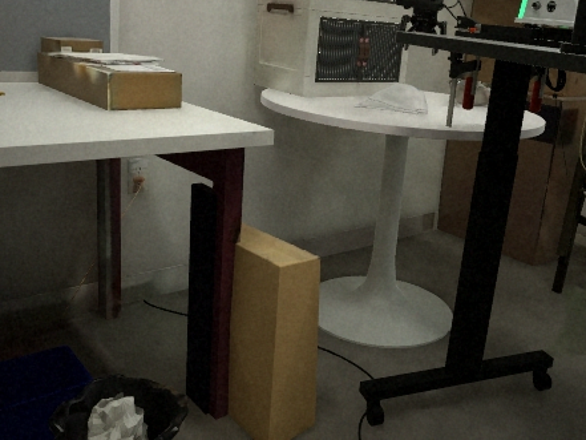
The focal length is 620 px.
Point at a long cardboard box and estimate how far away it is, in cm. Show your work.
Location: (136, 87)
Endpoints: (105, 110), (111, 69)
Size in the image = √((111 - 105)² + (110 - 69)²) = 41 px
Physical size ≈ 9.2 cm
Distance = focal length × physical size / size in the image = 620 × 9.2 / 41 = 139.1 cm
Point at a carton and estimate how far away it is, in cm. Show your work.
Location: (262, 358)
Endpoints: (230, 330), (317, 333)
Size in the image = √((317 - 230)² + (333 - 330)²) = 87 px
Physical size ≈ 21.5 cm
Distance = focal length × physical size / size in the image = 620 × 21.5 / 87 = 153.2 cm
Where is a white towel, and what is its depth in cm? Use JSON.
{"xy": [407, 103], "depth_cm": 184.9}
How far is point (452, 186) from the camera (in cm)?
302.4
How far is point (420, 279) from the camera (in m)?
2.524
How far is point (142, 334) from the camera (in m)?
1.927
